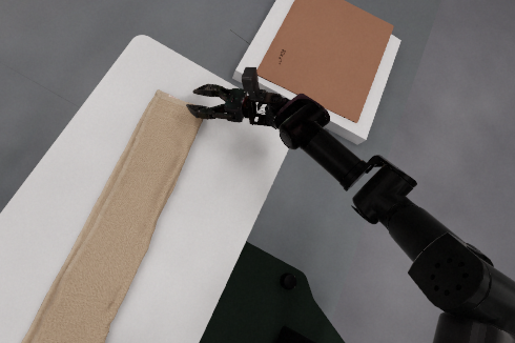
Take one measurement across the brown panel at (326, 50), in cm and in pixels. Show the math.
Physical size ≈ 67.0 cm
Edges: (279, 27), (375, 75)
Apparent size = √((375 - 279)² + (75 - 27)²) = 107 px
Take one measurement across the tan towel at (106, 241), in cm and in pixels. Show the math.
Physical size ≈ 17.5 cm
Edges: (82, 229), (141, 260)
Apparent size = √((141 - 82)² + (260 - 229)²) = 67 px
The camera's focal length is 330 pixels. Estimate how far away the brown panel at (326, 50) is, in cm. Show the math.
Depth = focal length × physical size / apparent size = 330 × 67.0 / 107 = 206.6 cm
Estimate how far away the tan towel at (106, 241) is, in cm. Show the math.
Depth = focal length × physical size / apparent size = 330 × 17.5 / 67 = 86.2 cm
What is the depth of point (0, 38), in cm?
175.4
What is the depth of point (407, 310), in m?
1.807
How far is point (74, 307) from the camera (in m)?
0.792
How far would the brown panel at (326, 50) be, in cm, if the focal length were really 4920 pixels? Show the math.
Depth = focal length × physical size / apparent size = 4920 × 67.0 / 107 = 3080.7 cm
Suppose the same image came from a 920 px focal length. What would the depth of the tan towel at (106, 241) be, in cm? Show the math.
Depth = focal length × physical size / apparent size = 920 × 17.5 / 67 = 240.3 cm
